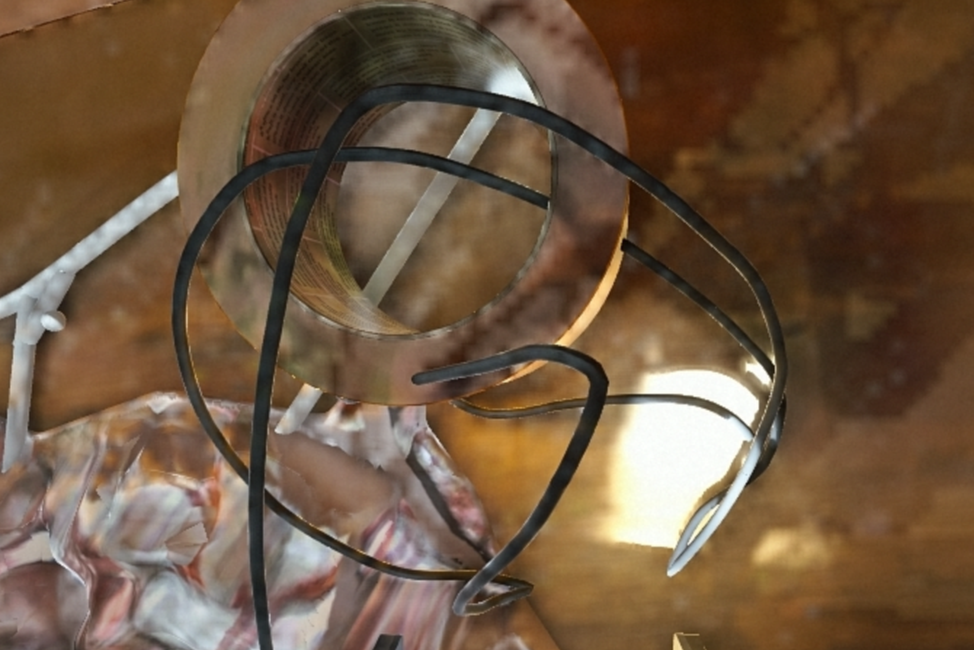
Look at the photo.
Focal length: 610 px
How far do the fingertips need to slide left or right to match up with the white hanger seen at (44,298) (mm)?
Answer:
Left by 177 mm
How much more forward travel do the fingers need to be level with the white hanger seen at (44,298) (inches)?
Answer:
1.1 in
